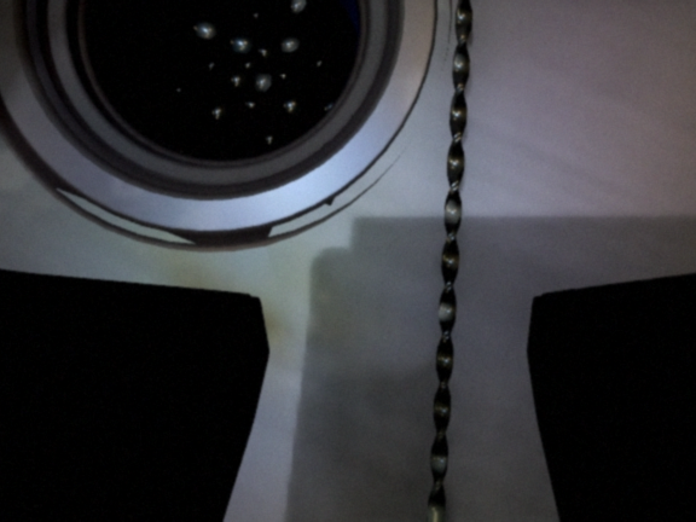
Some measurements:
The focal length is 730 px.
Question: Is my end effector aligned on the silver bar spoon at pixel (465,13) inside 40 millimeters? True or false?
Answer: true

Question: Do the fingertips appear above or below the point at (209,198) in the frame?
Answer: The fingertips appear below the point at (209,198) in the frame.

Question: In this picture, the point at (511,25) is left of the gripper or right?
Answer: Right, no doubt.

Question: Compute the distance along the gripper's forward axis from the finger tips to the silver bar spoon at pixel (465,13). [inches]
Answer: 3.5 inches along the approach axis.

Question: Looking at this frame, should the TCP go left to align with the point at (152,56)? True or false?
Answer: true

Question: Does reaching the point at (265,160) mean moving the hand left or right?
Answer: The point at (265,160)? left.

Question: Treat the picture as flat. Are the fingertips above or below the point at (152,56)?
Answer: The fingertips appear below the point at (152,56) in the picture.

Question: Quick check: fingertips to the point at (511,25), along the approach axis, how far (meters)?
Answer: That'd be 0.091 meters.

